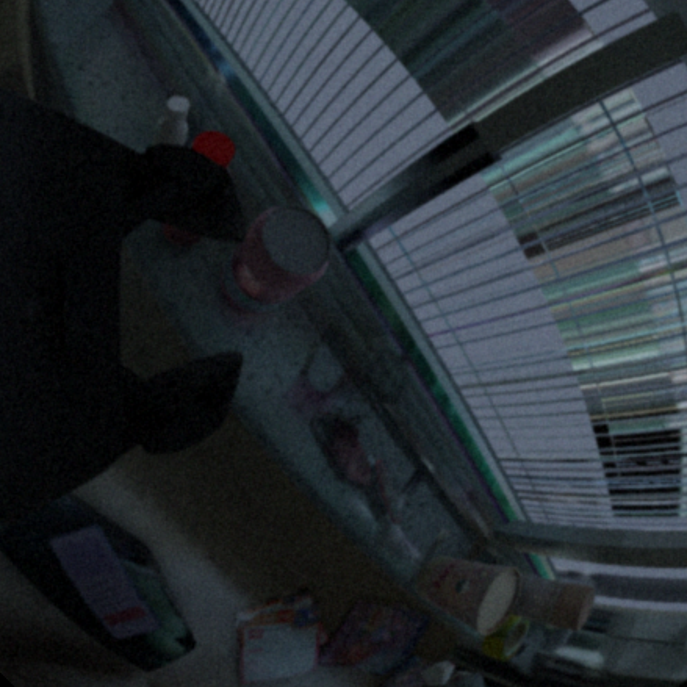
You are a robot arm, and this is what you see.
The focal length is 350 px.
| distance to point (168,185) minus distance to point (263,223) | -127 millimeters |
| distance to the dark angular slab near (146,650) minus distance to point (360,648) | -210 millimeters |
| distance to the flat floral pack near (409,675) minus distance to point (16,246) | 487 millimeters |
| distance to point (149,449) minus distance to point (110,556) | -179 millimeters |
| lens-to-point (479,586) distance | 303 millimeters |
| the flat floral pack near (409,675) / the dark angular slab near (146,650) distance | 597 millimeters |
